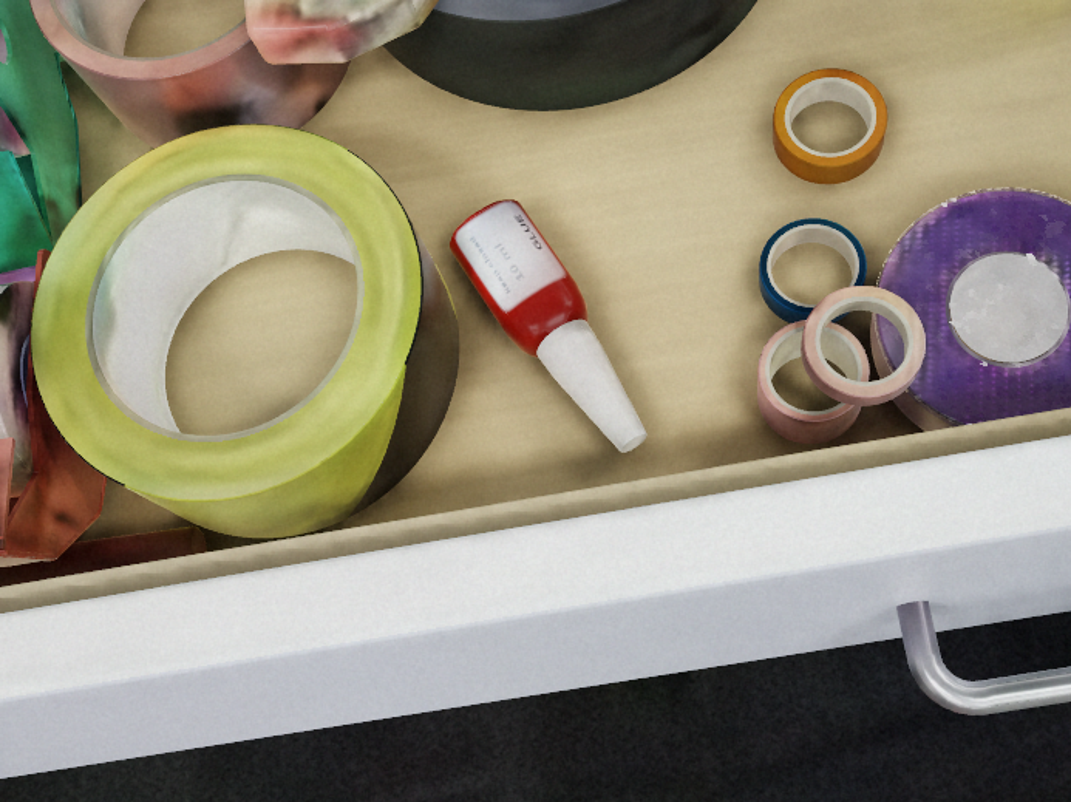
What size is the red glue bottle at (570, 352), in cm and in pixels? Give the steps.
True span ≈ 8.7 cm
Edges: (476, 211), (634, 447)
Span in pixels = sqrt((634 - 476)^2 + (447 - 211)^2) = 284 px
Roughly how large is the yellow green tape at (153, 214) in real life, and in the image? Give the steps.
True span ≈ 12.2 cm
Edges: (65, 228), (440, 424)
Span in pixels = sqrt((440 - 65)^2 + (424 - 228)^2) = 423 px
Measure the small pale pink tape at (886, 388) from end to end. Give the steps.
True span ≈ 3.3 cm
Edges: (807, 318), (917, 373)
Span in pixels = sqrt((917 - 807)^2 + (373 - 318)^2) = 123 px
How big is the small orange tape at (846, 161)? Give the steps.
True span ≈ 3.7 cm
Edges: (830, 67), (830, 183)
Span in pixels = 183 - 67 = 116 px
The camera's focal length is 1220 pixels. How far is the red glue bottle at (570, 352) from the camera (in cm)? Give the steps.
Depth = focal length * true span / span in pixels = 1220 * 8.7 / 284 = 37.4 cm
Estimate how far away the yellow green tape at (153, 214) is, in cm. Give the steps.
Depth = focal length * true span / span in pixels = 1220 * 12.2 / 423 = 35.2 cm
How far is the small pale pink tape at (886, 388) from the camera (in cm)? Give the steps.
Depth = focal length * true span / span in pixels = 1220 * 3.3 / 123 = 32.7 cm
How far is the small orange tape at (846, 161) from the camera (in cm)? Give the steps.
Depth = focal length * true span / span in pixels = 1220 * 3.7 / 116 = 38.9 cm
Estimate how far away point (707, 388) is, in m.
0.368
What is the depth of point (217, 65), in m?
0.367
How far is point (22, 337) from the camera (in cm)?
34.8
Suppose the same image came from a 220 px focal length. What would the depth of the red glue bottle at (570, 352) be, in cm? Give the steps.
Depth = focal length * true span / span in pixels = 220 * 8.7 / 284 = 6.7 cm
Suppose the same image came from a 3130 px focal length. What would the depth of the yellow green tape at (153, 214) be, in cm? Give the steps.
Depth = focal length * true span / span in pixels = 3130 * 12.2 / 423 = 90.3 cm
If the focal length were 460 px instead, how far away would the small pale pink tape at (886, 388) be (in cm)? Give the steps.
Depth = focal length * true span / span in pixels = 460 * 3.3 / 123 = 12.3 cm
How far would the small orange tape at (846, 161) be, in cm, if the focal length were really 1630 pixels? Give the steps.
Depth = focal length * true span / span in pixels = 1630 * 3.7 / 116 = 52.0 cm
